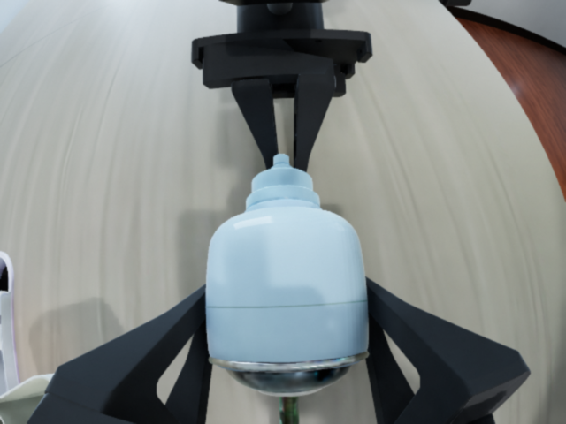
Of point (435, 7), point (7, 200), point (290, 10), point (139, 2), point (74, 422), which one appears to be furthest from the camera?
point (139, 2)

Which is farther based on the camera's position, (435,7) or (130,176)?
(435,7)

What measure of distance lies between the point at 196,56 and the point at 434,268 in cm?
20.1

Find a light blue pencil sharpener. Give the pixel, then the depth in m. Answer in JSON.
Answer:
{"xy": [265, 333], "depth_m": 0.078}

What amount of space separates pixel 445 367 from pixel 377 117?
0.681ft

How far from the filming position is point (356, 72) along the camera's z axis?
9.14 inches

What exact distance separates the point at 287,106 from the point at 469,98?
0.194 m

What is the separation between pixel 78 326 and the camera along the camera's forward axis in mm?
157

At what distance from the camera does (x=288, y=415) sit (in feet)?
0.276

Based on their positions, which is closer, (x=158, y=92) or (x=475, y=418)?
(x=475, y=418)

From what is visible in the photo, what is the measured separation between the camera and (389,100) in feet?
0.721

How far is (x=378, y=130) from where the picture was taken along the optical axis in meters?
0.208

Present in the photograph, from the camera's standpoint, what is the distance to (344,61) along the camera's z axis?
0.164 m

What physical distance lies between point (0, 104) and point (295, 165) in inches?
20.91

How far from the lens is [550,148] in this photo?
3.593ft

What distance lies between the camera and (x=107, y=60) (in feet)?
0.853

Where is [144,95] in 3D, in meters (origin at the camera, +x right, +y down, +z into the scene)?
(-0.137, -0.115, 0.230)

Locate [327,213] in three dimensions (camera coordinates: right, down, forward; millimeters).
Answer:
(16, 0, 96)
